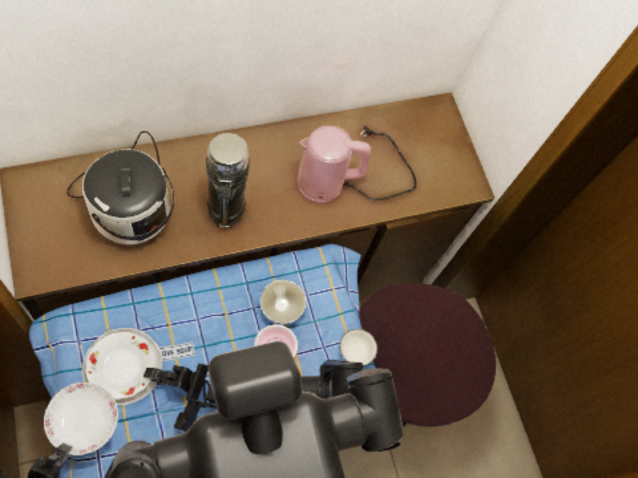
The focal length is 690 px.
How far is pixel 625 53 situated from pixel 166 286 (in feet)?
4.308

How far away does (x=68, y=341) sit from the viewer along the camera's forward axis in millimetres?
1854

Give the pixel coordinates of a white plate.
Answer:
(121, 369)

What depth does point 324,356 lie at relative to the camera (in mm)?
1941

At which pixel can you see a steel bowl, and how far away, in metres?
(286, 311), 1.975 metres

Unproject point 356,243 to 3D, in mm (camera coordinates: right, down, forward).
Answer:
(122, 15, 2214)

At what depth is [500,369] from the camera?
110.80 inches

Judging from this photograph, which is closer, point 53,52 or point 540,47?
point 53,52

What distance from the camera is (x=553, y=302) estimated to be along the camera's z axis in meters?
2.355

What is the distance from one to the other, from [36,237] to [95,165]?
297 millimetres

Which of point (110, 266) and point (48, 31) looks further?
point (110, 266)

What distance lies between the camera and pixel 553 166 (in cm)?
187.3

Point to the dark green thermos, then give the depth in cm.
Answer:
(229, 199), 188.4 cm

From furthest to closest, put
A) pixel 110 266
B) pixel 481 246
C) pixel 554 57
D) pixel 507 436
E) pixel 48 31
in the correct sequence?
pixel 507 436 → pixel 481 246 → pixel 110 266 → pixel 554 57 → pixel 48 31

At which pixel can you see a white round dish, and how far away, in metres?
(91, 429), 1.702 metres

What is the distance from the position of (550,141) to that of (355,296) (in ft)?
2.349

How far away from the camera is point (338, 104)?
221.5cm

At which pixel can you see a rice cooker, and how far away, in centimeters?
(140, 202), 178.5 centimeters

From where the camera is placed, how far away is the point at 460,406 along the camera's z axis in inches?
80.98

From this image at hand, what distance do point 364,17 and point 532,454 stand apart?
70.99 inches

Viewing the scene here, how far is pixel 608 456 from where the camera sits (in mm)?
2210

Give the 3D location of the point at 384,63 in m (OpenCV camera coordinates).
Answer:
(0.199, -0.534, 2.082)
